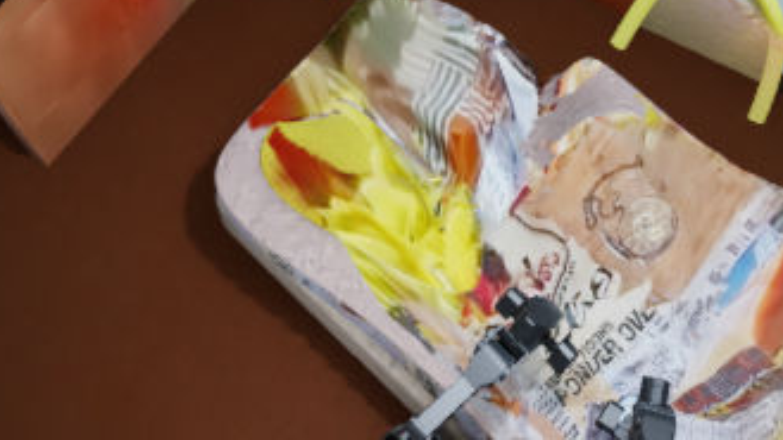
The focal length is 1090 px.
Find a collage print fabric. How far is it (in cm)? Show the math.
Position in the image: (327, 172)
Edge pixels: (274, 123), (483, 269)
Size in the image = √((483 - 274)² + (269 - 123)²) = 255 px
Actual size ≈ 65.7 cm
Distance from the camera = focal length × actual size / size in the image = 1090 × 65.7 / 255 = 280.8 cm
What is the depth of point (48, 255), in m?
3.177
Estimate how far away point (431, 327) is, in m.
2.531
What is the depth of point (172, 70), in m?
3.458
